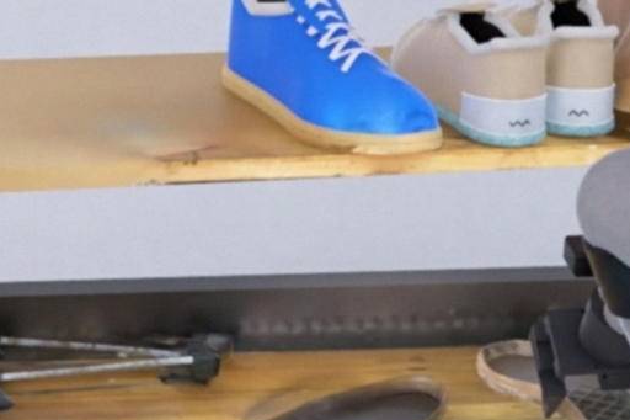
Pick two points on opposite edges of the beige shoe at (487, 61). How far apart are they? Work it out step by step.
True size ≈ 9.7 cm
Endpoints: (449, 123), (510, 25)
Apparent size = sqrt((510 - 449)^2 + (123 - 25)^2) = 115 px
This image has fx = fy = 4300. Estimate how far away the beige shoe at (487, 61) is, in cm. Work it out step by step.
Distance = focal length * true size / apparent size = 4300 * 9.7 / 115 = 362.7 cm
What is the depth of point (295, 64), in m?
3.651
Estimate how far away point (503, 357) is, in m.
3.763
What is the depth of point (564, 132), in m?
3.658
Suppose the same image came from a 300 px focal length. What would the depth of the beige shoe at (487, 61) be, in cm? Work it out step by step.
Distance = focal length * true size / apparent size = 300 * 9.7 / 115 = 25.3 cm
